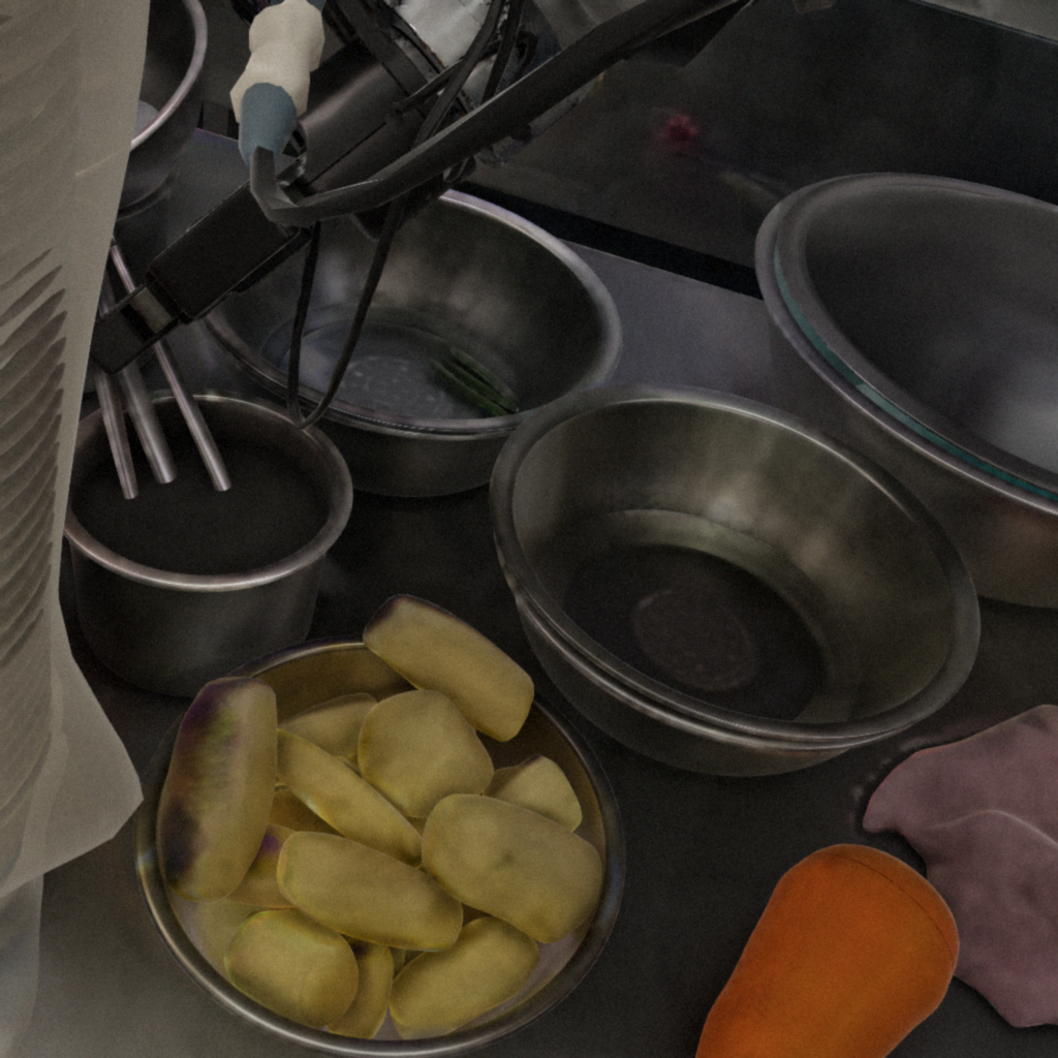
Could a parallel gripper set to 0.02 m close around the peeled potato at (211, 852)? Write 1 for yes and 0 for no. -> 0
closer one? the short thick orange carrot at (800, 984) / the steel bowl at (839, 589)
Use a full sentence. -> Of the short thick orange carrot at (800, 984) and the steel bowl at (839, 589), the shallower in depth is the short thick orange carrot.
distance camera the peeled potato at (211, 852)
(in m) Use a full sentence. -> In this image, the depth of the peeled potato at (211, 852) is roughly 0.426 m.
